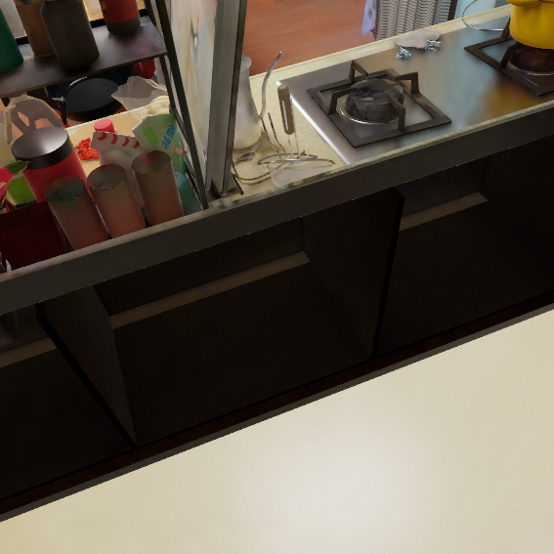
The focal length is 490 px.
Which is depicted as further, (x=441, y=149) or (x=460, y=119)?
(x=460, y=119)

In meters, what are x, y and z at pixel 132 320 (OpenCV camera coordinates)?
(-0.530, 0.161, 1.746)

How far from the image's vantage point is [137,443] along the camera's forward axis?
143.6cm

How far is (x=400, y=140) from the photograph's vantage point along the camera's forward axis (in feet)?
3.697

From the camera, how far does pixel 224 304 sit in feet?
5.817

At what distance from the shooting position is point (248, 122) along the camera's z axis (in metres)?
1.124

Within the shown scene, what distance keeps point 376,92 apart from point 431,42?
0.315m

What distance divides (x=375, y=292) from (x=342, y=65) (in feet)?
2.068

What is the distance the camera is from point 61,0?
0.643 m

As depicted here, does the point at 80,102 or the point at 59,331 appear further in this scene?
the point at 80,102

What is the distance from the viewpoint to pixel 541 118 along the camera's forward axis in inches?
42.04

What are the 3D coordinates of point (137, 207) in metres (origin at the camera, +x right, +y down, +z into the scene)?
(-0.263, -0.129, 0.903)

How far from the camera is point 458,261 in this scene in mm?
1845

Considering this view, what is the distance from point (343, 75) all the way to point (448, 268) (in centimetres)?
83.5

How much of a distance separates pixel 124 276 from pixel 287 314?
0.585 meters

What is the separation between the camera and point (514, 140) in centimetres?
108.2

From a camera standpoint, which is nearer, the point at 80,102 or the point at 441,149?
the point at 441,149
